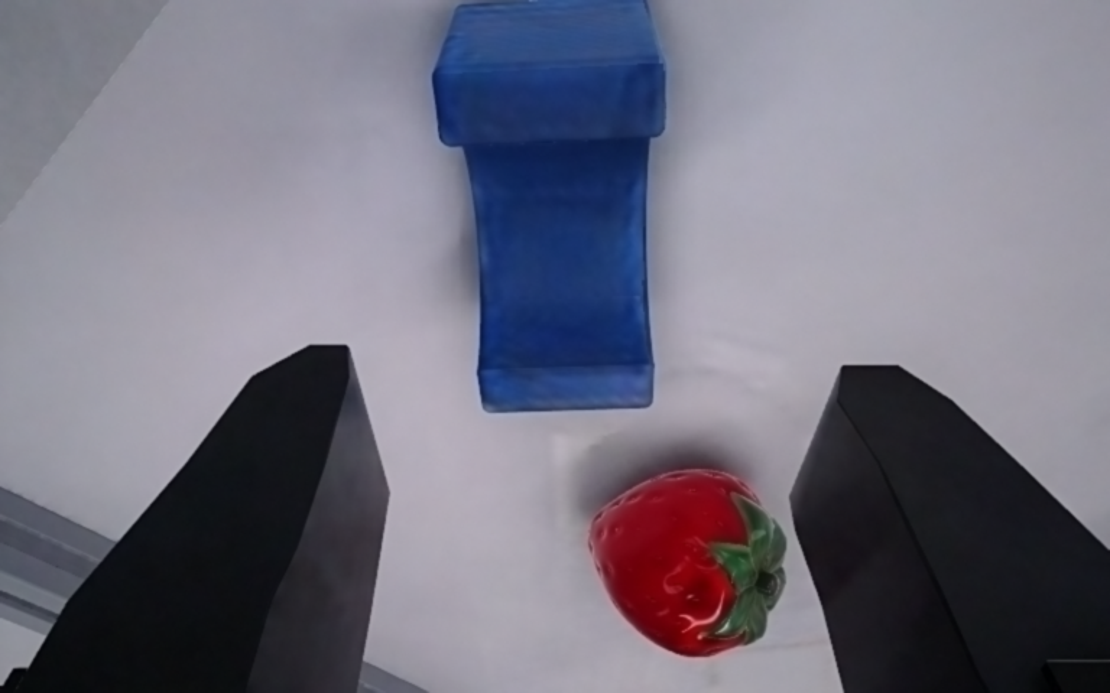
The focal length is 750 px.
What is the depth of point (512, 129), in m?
0.098
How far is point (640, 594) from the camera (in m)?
0.158
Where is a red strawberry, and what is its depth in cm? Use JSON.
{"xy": [677, 582], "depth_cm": 15.4}
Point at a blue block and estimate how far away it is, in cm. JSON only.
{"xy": [581, 85], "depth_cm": 9.4}
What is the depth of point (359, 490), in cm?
8.0
